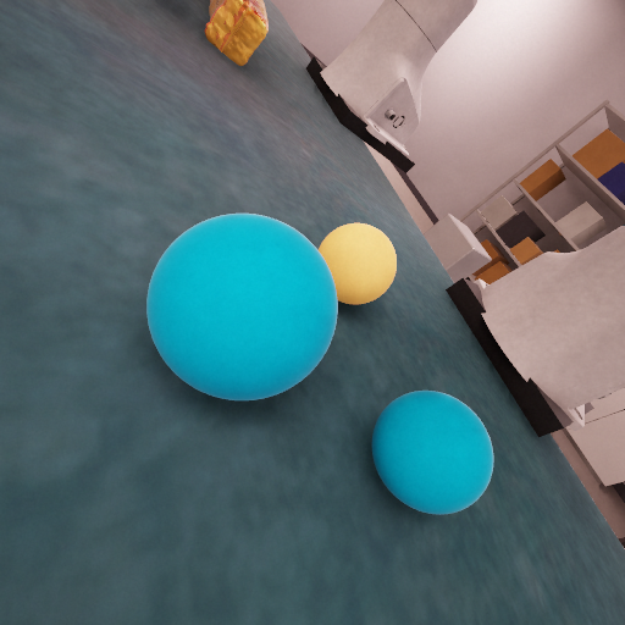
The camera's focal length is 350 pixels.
What's the depth of the yellow ball near <369, 265> in this frame? I need it in cm. Leave out the unit.
=> 19.1
How much extra distance from the camera does the yellow cookie pack near <233, 20> have compared with the small blue ball near <437, 468>? I need it in cm. Leave out the unit.
=> 21.3
Tell me how far into the scene the spot at pixel <313, 331> sits, measured from the camera. I need it in cm. Leave out the unit.
=> 9.9
Please report the distance between the lens and the large blue ball near <248, 338>. I need it in cm. Leave out the unit.
=> 9.0
Depth reading at the spot at pixel <470, 245>? I need it in cm. Leave out the unit.
=> 59.6
Depth of the spot at pixel <234, 12> from the viewer? I need it in cm. Leave out the unit.
=> 33.8
Does the camera see the spot at pixel <314, 313> from a shorter distance than the spot at pixel <425, 64>? Return a boolean.
=> true
Out of the spot at pixel <590, 352> and the spot at pixel <315, 76>, which is closer in?
=> spot at pixel <590, 352>
